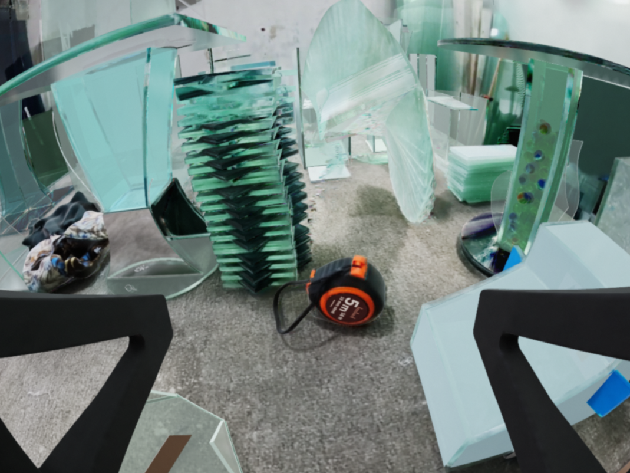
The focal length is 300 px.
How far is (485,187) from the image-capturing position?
0.467 metres

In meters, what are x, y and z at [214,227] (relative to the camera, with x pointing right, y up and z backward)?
(-0.108, 0.009, -0.309)

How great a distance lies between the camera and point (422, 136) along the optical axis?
0.908 ft

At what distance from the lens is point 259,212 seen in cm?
30.1

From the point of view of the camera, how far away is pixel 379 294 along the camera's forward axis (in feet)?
0.865

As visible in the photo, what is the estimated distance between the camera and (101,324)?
5.3 centimetres

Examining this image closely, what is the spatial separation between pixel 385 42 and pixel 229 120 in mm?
181

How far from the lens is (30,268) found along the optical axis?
338 millimetres

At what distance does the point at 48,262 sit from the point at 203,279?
26.2cm

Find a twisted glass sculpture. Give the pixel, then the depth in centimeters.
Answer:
(360, 73), 30.5 centimeters

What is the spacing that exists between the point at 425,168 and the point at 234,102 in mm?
203

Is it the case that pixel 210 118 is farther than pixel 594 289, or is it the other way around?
pixel 210 118

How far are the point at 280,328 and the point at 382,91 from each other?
0.265 metres

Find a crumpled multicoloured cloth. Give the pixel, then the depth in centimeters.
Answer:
(75, 259), 34.4 centimeters

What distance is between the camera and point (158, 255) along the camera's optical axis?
353 mm

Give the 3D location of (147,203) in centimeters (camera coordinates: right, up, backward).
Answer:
(-20.0, 3.6, -31.7)

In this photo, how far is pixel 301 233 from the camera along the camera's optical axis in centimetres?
35.3

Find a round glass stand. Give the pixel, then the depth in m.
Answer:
[484, 239], 0.372 m

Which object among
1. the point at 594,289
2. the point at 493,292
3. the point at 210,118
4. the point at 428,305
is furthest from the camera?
the point at 210,118

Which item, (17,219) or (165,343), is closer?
(165,343)
